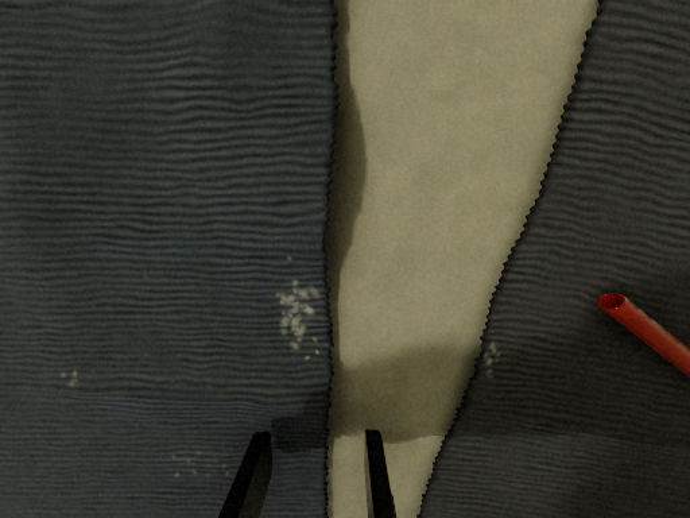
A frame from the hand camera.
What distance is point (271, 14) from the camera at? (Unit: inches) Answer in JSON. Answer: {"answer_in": 2.6}
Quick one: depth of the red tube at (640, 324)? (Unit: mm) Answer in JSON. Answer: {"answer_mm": 79}
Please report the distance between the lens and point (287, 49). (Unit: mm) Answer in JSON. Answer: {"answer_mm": 70}
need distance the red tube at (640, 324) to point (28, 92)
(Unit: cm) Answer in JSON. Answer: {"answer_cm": 22.3}
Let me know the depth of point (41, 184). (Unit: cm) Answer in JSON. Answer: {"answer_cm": 7.4}
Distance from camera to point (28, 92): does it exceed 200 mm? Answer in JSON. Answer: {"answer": false}
